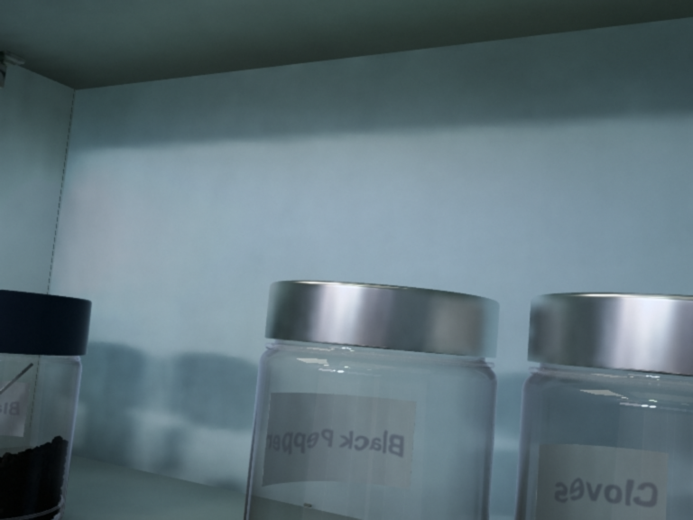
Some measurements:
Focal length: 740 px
Identify the one closer to the camera: the point at x=16, y=310 or the point at x=690, y=338. Answer in a sentence.
Answer:
Of the point at x=16, y=310 and the point at x=690, y=338, nearest the camera position is the point at x=690, y=338.
Identify the one closer to the camera: the point at x=22, y=63 or the point at x=691, y=371. Answer in a sentence.
Answer:
Of the point at x=22, y=63 and the point at x=691, y=371, nearest the camera position is the point at x=691, y=371.
Identify the one closer to the camera: the point at x=547, y=350 or the point at x=475, y=315. Answer in a sentence.
Answer:
Of the point at x=547, y=350 and the point at x=475, y=315, nearest the camera position is the point at x=547, y=350.
How far does the camera sit from the point at x=393, y=337, in centimeters? Roughly is fine. Answer in a sentence.
Answer:
In camera coordinates, the point at x=393, y=337 has a depth of 21 centimetres.
Estimate, in the real 3D scene, the distance from the point at x=475, y=315 to the point at x=691, y=371. (Unit: centimeters) Roughly is fine. Answer in a sentence.
Answer:
A straight line from the point at x=475, y=315 to the point at x=691, y=371 would be 7 centimetres long.
